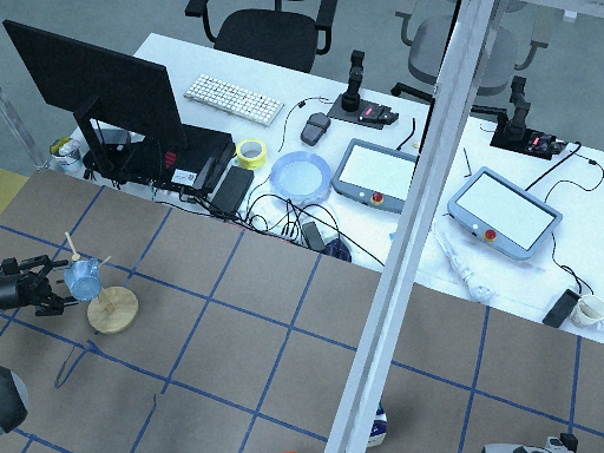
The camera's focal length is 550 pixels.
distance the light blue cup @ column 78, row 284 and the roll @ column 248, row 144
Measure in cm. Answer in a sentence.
It's about 85 centimetres.

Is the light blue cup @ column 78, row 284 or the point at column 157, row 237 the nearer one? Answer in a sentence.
That's the light blue cup @ column 78, row 284.

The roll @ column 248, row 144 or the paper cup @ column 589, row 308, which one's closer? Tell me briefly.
The paper cup, it seems.

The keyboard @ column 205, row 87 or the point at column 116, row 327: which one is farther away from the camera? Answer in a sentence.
The keyboard @ column 205, row 87 sits farther back.

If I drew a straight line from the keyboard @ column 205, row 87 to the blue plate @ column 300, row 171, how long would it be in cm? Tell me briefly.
Approximately 53 centimetres.

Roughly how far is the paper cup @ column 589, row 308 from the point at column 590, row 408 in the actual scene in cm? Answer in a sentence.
My estimate is 31 centimetres.

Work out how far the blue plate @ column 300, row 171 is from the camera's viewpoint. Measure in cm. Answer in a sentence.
Its depth is about 186 centimetres.

